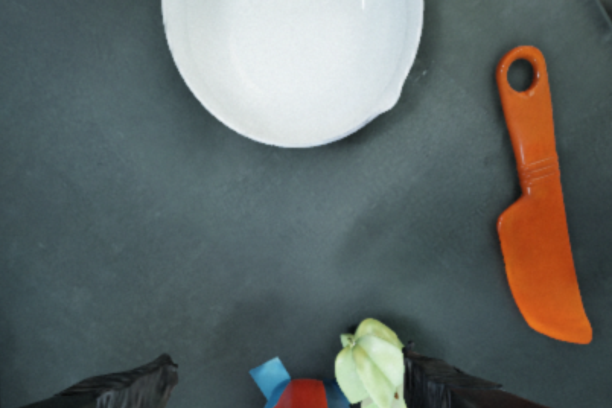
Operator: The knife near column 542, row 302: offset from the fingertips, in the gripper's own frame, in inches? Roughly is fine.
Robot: right: 6; down: 1; forward: 4
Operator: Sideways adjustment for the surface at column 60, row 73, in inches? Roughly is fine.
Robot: left: 6
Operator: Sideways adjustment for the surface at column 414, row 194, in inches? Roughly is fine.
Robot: right: 3
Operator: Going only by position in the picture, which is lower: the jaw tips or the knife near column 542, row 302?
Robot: the jaw tips
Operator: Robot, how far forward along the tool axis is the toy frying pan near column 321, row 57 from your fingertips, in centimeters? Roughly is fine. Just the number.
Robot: 7
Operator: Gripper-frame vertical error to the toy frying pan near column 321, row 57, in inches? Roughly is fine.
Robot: up: 5
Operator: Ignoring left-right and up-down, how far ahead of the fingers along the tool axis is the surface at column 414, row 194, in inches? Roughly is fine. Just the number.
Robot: 3
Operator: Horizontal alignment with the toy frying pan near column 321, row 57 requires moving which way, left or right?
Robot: right
